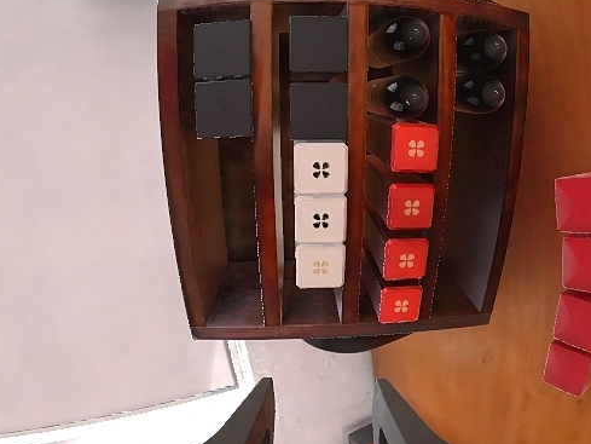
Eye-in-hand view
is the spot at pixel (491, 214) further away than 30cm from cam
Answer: No
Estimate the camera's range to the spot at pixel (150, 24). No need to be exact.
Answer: 33cm
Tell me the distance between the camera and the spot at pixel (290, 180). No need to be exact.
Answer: 23cm
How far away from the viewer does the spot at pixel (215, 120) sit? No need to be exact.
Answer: 14cm
